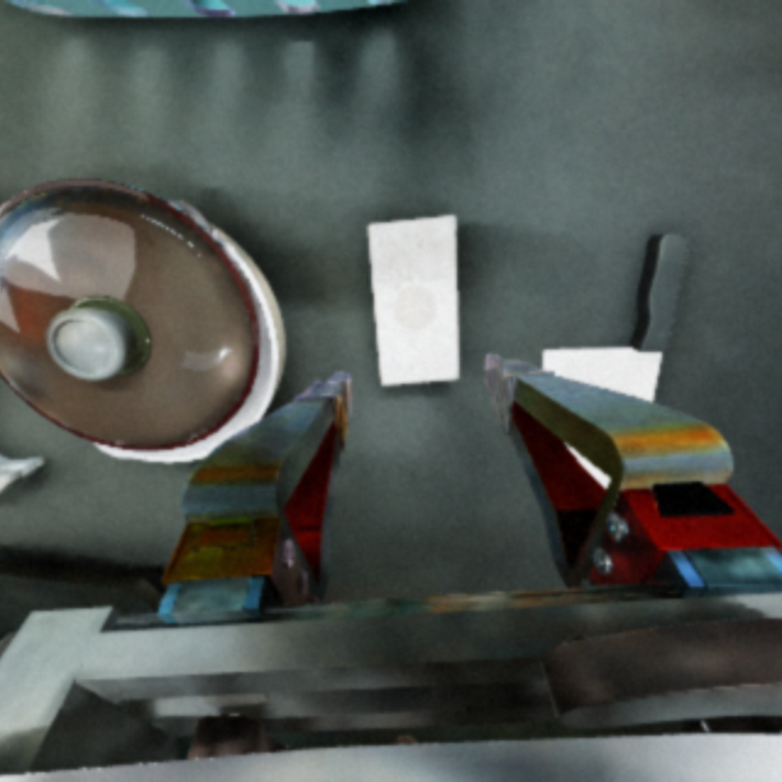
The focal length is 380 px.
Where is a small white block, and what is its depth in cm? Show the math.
Location: (428, 353)
Edge pixels: (411, 220), (424, 381)
Size in the image = √((424 − 411)² + (381 − 220)²) = 162 px
Real size ≈ 7.0 cm
Depth = focal length × real size / size in the image = 380 × 7.0 / 162 = 16.4 cm
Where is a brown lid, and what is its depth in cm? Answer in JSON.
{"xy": [94, 338], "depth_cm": 13.5}
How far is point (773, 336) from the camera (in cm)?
18.8
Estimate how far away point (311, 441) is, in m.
0.098
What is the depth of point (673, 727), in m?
0.280
